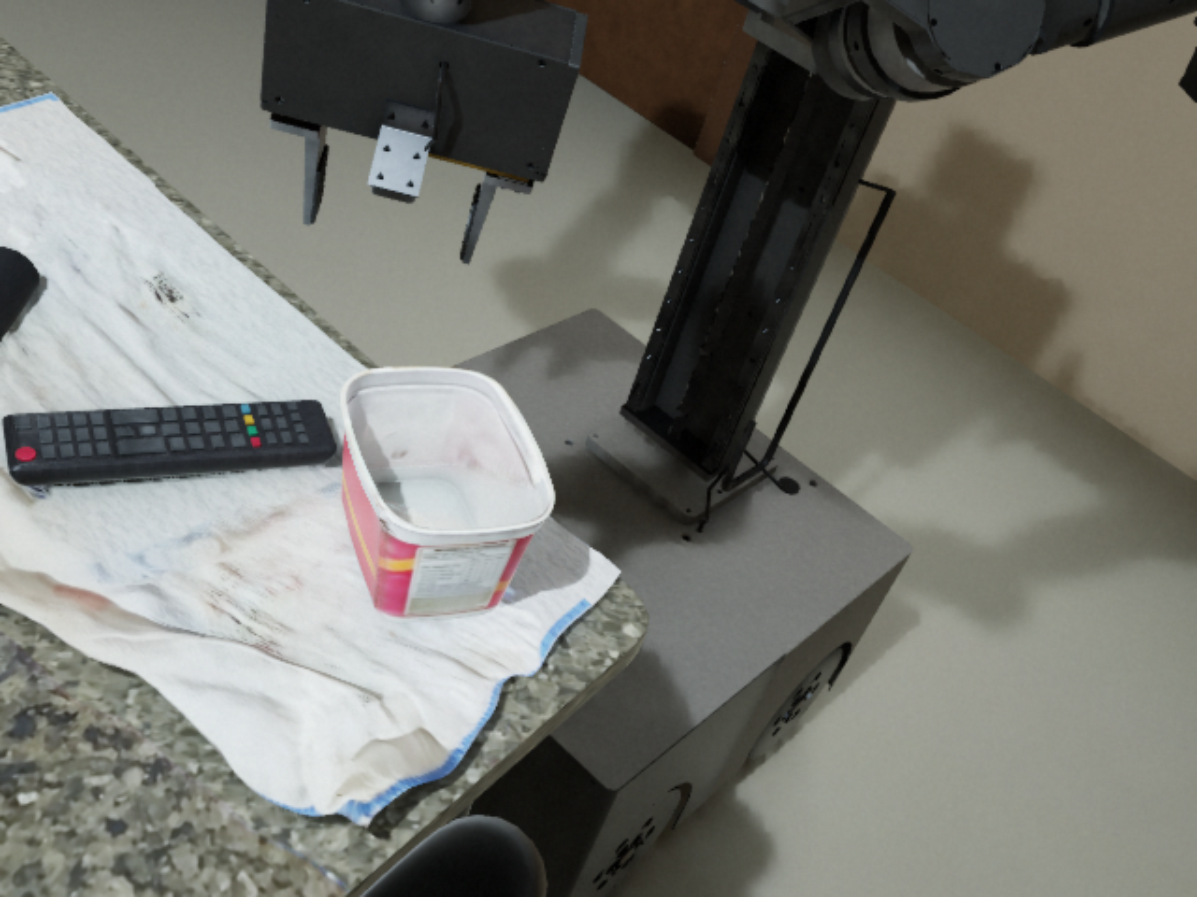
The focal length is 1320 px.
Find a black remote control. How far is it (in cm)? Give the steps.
Pixel: (159, 430)
Edge pixels: (5, 450), (332, 433)
Size in the image = sqrt((332 - 5)^2 + (450 - 433)^2) = 327 px
True size ≈ 16.9 cm
Distance = focal length * true size / size in the image = 1320 * 16.9 / 327 = 68.2 cm
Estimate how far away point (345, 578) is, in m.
0.699
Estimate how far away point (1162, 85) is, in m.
2.293
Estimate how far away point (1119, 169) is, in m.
2.390
